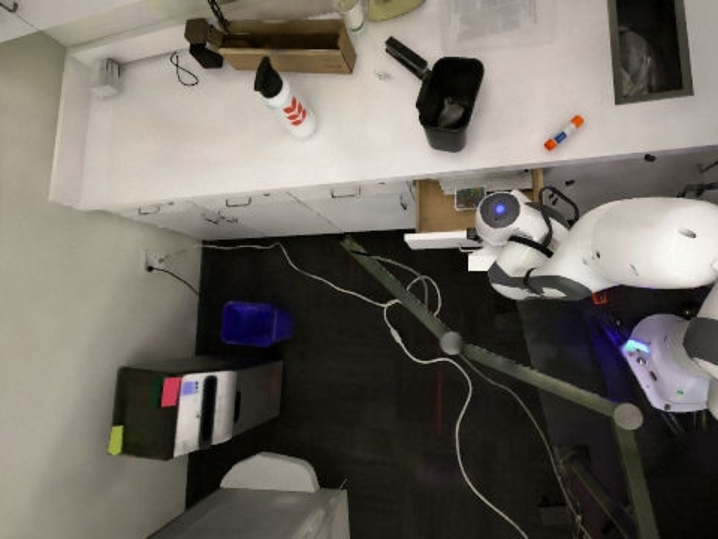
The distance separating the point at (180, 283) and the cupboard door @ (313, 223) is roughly 0.8 m.
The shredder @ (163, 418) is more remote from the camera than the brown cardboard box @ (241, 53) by 0.3 m.
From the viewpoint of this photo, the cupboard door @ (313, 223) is 1.8 m away.
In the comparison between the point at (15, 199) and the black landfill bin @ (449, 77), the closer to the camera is the black landfill bin @ (449, 77).
